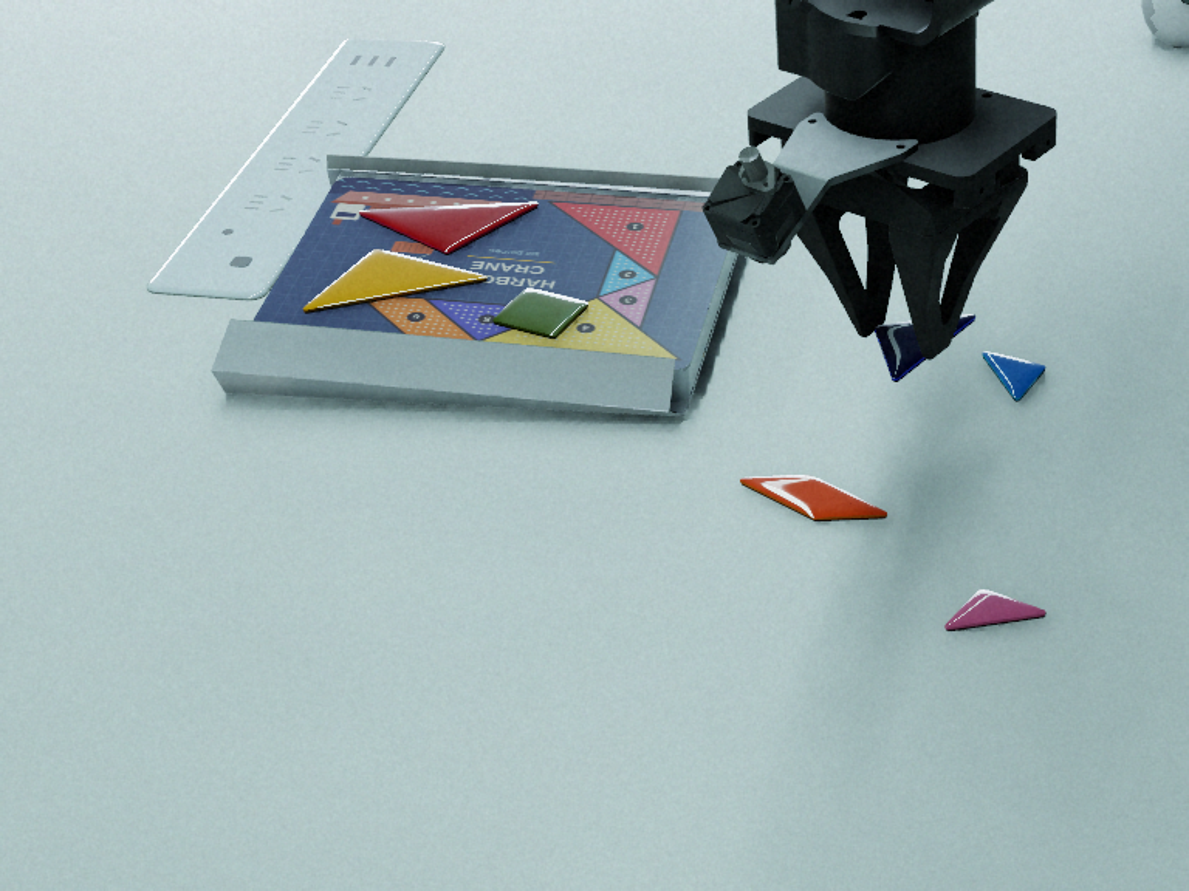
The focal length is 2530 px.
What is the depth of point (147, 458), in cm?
106.1
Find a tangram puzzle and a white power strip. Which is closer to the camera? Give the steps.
Tangram puzzle: at (431, 348), depth ≈ 107.0 cm
White power strip: at (186, 265), depth ≈ 119.8 cm
Comparison: 107.0 < 119.8
Answer: tangram puzzle
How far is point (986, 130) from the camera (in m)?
0.94
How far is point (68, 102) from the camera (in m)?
1.37
